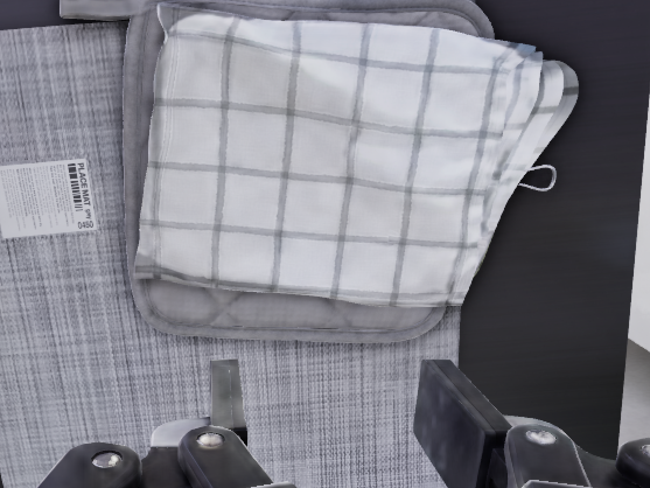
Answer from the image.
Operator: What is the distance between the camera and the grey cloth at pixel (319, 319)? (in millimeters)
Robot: 440mm.
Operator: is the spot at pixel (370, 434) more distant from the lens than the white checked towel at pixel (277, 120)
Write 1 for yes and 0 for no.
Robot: 1
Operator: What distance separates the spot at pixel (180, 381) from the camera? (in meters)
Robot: 0.446m.
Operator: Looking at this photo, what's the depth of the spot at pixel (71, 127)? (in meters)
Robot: 0.396m.
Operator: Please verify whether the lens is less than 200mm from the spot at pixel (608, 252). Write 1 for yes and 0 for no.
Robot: 0
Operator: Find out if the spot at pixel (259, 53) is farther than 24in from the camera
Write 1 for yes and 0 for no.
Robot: 0
